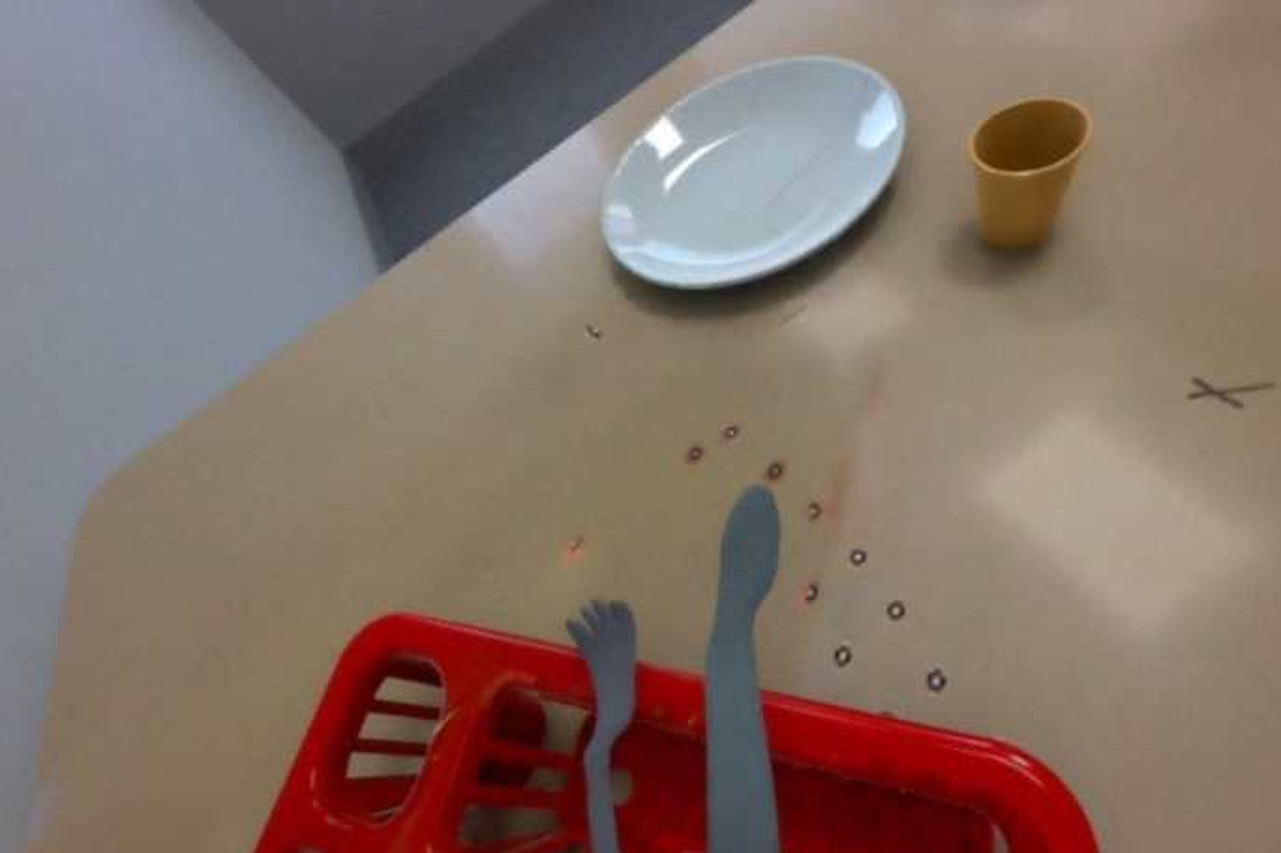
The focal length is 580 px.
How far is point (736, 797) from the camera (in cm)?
12.6
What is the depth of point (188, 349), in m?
0.848
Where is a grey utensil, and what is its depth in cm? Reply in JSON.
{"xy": [745, 552], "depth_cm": 14.3}
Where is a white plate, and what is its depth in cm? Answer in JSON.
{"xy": [683, 210], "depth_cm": 39.0}
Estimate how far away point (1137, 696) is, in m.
0.201
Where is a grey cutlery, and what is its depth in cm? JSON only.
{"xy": [612, 677], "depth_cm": 19.4}
